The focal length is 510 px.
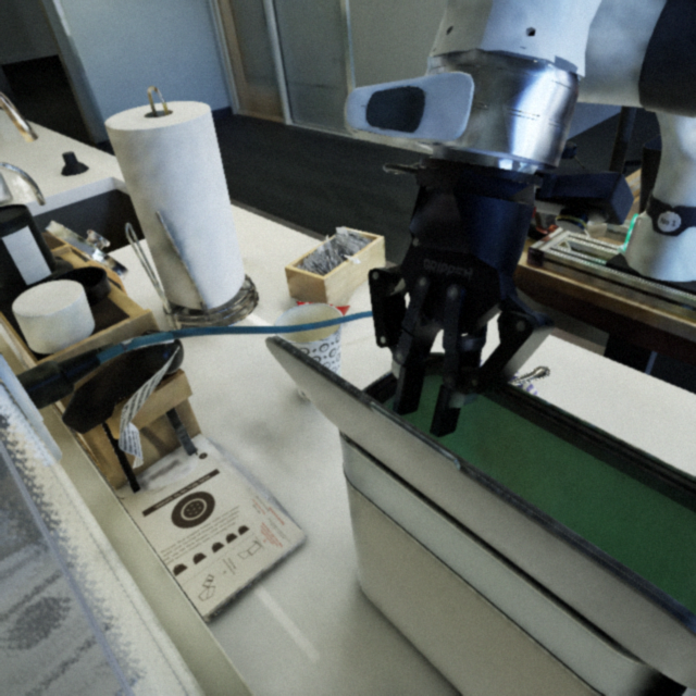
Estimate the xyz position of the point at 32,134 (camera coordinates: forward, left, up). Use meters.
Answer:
(1.153, 0.715, 0.484)

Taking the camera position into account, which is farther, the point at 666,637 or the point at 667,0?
the point at 667,0

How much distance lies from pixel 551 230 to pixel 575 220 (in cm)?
84.4

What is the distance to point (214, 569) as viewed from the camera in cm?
49.6

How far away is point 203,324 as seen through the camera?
860 mm

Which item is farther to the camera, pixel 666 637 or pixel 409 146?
pixel 409 146

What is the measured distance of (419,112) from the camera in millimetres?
273

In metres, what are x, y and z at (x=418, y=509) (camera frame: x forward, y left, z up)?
(0.310, -0.043, -0.098)

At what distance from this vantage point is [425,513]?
305 mm

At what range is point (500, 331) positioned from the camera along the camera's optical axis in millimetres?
300

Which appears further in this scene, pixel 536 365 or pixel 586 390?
pixel 536 365

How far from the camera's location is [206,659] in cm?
34.5

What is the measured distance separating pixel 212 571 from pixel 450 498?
0.338 m

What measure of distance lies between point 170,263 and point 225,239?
0.303ft

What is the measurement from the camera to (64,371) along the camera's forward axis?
0.375 m

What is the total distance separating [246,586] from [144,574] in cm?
11.7

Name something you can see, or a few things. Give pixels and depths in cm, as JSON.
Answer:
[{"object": "white round container", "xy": [41, 312], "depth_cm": 46.9}, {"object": "paper towel roll", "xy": [190, 206], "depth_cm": 72.6}, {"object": "dark round rack", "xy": [171, 309], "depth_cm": 83.9}, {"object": "flat printed slab", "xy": [211, 523], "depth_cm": 53.9}]

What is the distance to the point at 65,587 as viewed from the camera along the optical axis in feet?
0.202
